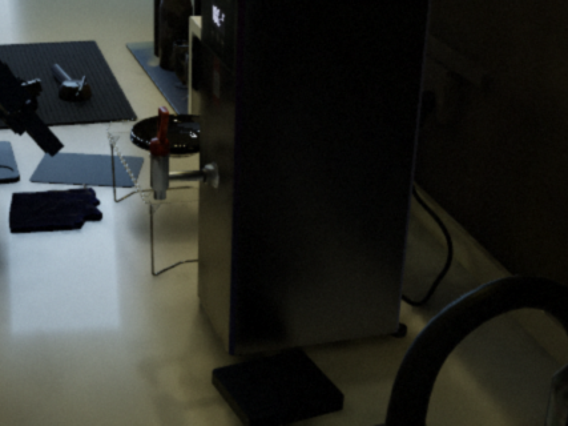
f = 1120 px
how much behind the tall appliance located at (282, 282) is the coffee filter holder located at (77, 88)
roughly 0.94 m

Would you say the blue cloth located at (59, 216) is behind the surface at (148, 85), depth-wise, from the camera's view? (Y/N)
N

Less than 0.4 m between the lens and the surface at (418, 424)? (Y/N)
N

How far away does the surface at (558, 20) sit from the point where this was shot?
roughly 1.54 m

